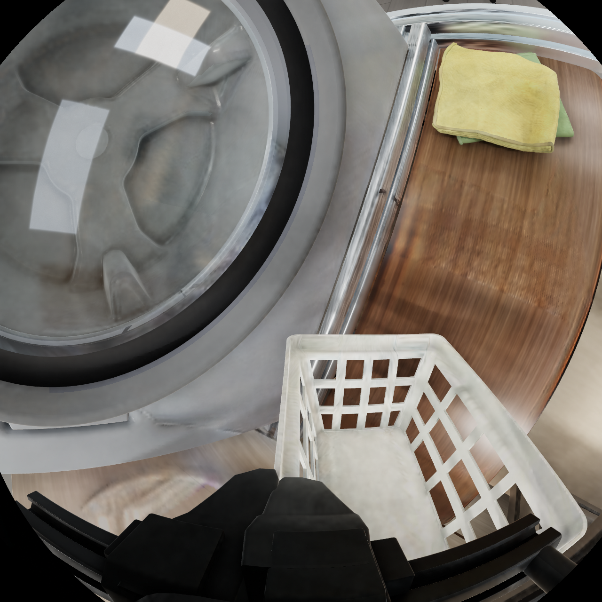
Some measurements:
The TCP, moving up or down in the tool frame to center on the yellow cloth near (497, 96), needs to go 214 millimeters up.
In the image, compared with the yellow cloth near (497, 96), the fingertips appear lower.
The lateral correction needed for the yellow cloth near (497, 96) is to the right.
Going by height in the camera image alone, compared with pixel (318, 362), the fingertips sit lower.
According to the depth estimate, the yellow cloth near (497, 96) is 118 millimeters from the camera.
